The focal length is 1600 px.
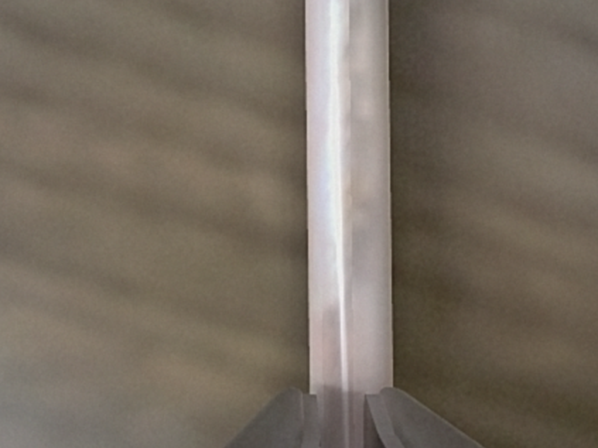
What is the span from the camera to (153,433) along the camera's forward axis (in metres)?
0.130

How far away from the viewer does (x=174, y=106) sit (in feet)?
0.428

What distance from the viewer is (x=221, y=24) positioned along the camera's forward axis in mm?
131

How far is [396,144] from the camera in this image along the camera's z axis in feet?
0.430

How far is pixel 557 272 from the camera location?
0.431 ft

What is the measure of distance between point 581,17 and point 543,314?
0.081ft

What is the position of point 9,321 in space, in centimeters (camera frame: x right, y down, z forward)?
(-2.4, 0.8, 13.0)

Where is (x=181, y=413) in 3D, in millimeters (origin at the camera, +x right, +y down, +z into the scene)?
(-10, 15, 130)

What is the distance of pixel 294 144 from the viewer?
131mm

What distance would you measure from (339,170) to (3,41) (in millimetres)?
32

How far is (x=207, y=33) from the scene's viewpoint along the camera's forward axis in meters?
0.130

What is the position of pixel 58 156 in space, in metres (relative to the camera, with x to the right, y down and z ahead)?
(-0.020, -0.006, 0.130)

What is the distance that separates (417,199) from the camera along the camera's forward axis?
13.1cm

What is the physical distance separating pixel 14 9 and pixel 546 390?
2.11 inches

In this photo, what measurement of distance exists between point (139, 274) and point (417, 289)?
0.023 m

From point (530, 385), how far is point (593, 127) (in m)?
0.022

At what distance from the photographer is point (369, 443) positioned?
10.7 centimetres
